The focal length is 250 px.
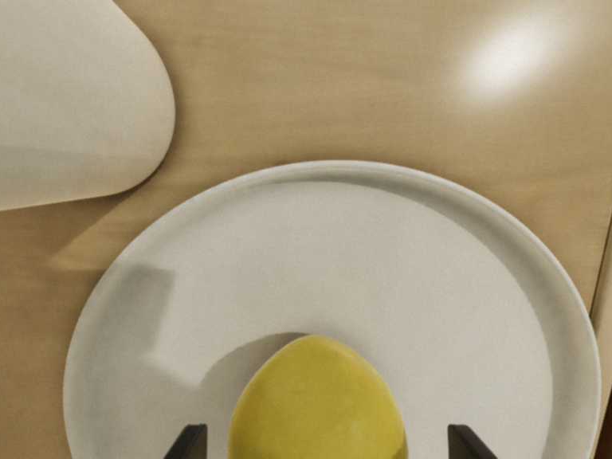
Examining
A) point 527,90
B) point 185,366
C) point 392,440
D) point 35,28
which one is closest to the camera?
point 35,28

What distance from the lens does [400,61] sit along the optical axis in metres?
0.110

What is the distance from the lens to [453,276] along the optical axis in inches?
4.81

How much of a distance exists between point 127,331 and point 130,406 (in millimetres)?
46

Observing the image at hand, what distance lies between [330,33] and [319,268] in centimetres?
10.7

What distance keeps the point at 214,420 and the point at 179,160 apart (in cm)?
14.2

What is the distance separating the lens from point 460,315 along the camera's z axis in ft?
0.413

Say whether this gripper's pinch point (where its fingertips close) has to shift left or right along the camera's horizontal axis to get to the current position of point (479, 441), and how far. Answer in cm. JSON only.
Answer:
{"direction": "right", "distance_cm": 4.6}

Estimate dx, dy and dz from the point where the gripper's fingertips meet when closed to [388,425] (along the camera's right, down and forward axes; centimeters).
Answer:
(1.9, -1.4, -1.8)

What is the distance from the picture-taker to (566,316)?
0.391 ft

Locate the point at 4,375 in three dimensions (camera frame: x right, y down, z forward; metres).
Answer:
(-0.168, 0.082, 0.144)

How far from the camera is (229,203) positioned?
0.117 metres

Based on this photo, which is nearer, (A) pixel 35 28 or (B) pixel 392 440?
(A) pixel 35 28

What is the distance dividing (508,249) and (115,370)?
0.696 ft

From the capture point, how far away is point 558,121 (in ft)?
0.369

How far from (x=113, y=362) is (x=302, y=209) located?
5.10 inches

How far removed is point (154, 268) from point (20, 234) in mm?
71

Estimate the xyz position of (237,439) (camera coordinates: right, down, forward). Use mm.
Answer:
(-23, 72, 86)

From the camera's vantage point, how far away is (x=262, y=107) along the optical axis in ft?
0.377

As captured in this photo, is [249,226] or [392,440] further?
[249,226]

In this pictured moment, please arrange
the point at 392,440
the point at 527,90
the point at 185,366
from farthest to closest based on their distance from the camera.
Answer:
the point at 185,366
the point at 527,90
the point at 392,440

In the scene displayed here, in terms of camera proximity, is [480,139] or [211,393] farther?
[211,393]

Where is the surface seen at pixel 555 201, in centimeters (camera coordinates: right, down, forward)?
(12.5, -1.4, 11.9)

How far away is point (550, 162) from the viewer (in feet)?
0.380

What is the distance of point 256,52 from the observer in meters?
0.111

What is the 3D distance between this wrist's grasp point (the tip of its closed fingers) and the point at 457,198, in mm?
111

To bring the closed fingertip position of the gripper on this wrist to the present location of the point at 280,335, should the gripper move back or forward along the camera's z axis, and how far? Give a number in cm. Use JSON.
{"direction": "forward", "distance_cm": 3.0}
